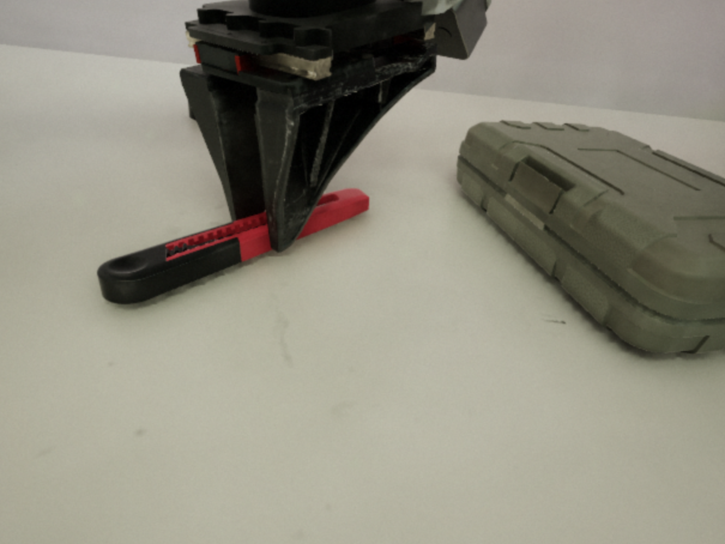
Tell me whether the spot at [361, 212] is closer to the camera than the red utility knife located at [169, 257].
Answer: no
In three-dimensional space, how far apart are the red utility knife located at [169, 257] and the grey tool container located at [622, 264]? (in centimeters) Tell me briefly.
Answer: roughly 18.8 cm
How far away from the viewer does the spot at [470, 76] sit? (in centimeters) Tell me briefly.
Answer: 67.5 cm.
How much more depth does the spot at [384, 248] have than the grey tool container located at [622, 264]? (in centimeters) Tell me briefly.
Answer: Something like 6.3 cm.
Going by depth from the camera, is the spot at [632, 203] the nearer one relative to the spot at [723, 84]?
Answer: yes
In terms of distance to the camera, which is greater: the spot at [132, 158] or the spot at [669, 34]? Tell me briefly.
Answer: The spot at [669, 34] is deeper.
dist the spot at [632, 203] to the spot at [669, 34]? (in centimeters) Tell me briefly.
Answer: That's roughly 59.8 cm.
